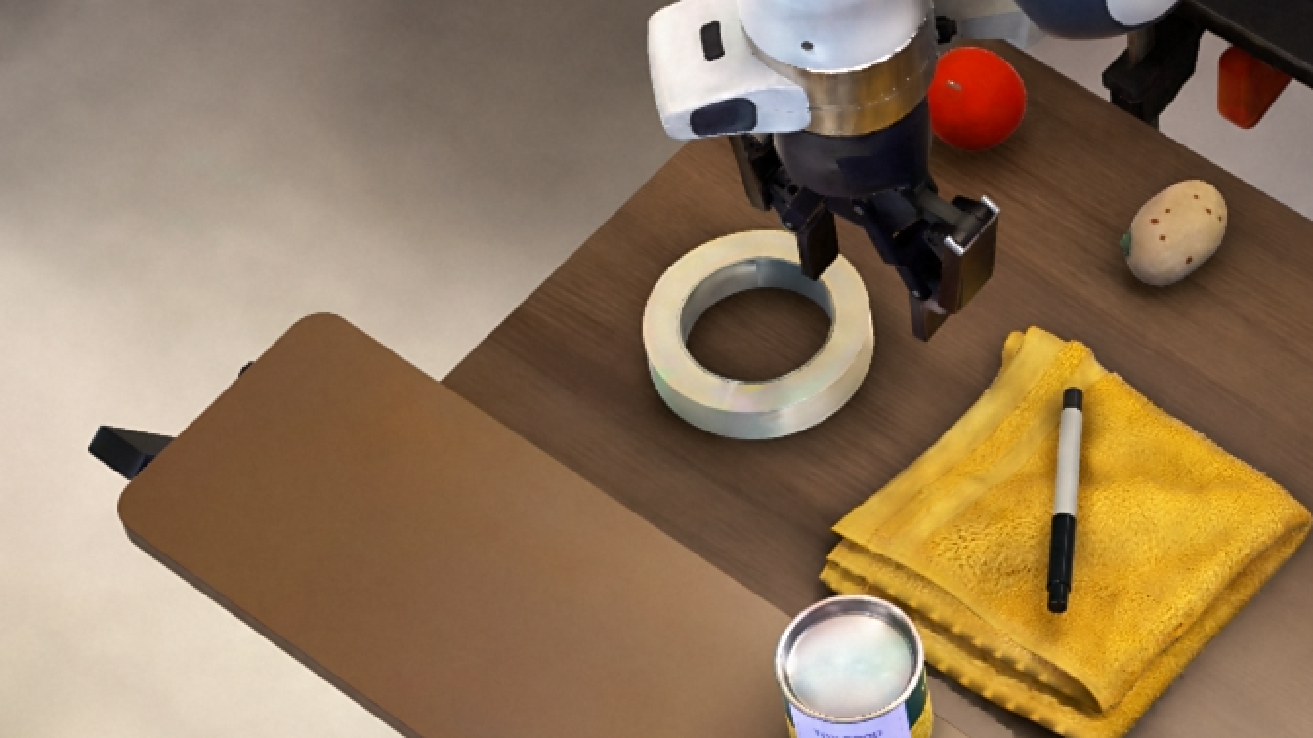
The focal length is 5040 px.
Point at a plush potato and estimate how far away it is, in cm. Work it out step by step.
Pixel: (1192, 233)
Edge pixels: (1130, 269), (1220, 194)
Size in pixels = √((1220 − 1130)² + (269 − 194)²) = 117 px
Real size ≈ 6.0 cm
Depth = focal length × real size ÷ size in pixels = 5040 × 6.0 ÷ 117 = 258.5 cm
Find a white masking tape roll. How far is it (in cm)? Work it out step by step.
Pixel: (774, 397)
Edge pixels: (646, 350), (871, 318)
Size in pixels = √((871 − 646)² + (350 − 318)²) = 227 px
Real size ≈ 11.2 cm
Depth = focal length × real size ÷ size in pixels = 5040 × 11.2 ÷ 227 = 248.7 cm
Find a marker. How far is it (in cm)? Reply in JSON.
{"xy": [1071, 395], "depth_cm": 245.1}
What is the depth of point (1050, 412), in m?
2.463
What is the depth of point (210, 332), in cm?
347.5
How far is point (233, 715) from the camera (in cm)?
329.5
